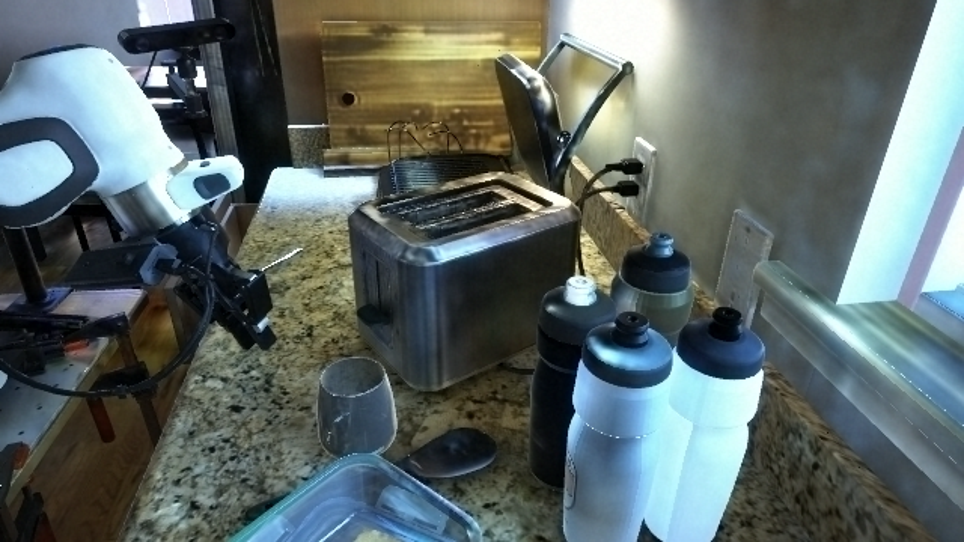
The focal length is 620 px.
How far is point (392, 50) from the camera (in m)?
1.372
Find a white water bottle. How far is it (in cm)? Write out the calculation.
Location: (618, 417)
Edge pixels: (571, 422), (659, 433)
Apparent size = √((659 - 571)² + (433 - 422)²) = 89 px
True size ≈ 7.0 cm
Depth = focal length · true size / apparent size = 620 · 7.0 / 89 = 48.8 cm
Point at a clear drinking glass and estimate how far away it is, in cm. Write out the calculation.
Location: (356, 396)
Edge pixels: (316, 410), (394, 402)
Apparent size = √((394 - 316)² + (410 - 402)²) = 78 px
True size ≈ 7.8 cm
Depth = focal length · true size / apparent size = 620 · 7.8 / 78 = 62.0 cm
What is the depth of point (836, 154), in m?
0.541
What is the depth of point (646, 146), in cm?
91.7
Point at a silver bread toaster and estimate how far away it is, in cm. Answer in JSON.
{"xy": [445, 322], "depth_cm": 69.4}
